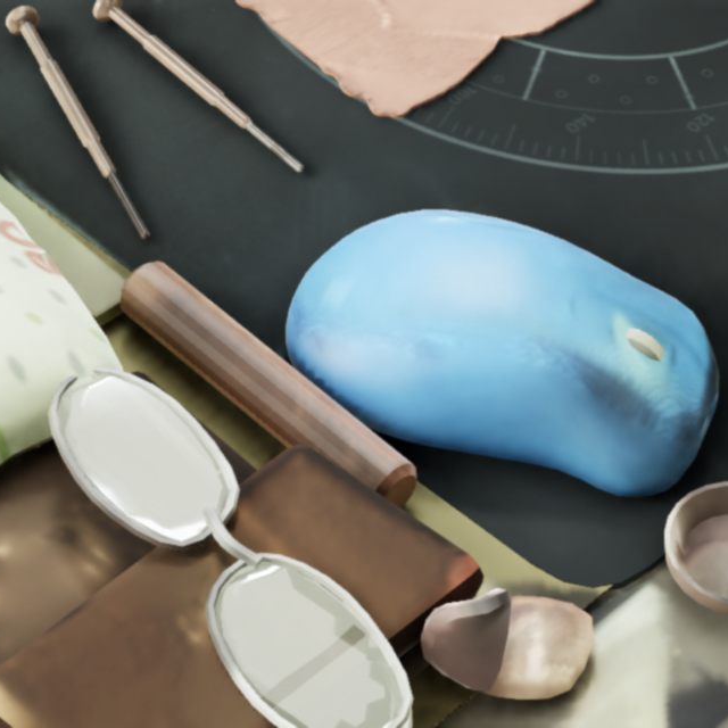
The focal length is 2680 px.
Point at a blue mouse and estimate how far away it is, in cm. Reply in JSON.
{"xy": [539, 354], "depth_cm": 72.2}
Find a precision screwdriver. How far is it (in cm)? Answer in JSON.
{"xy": [188, 74], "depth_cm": 82.2}
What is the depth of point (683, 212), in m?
0.81
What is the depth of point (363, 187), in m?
0.80
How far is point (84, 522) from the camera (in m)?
0.69
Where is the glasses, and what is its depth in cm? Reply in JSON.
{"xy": [121, 422], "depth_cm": 68.8}
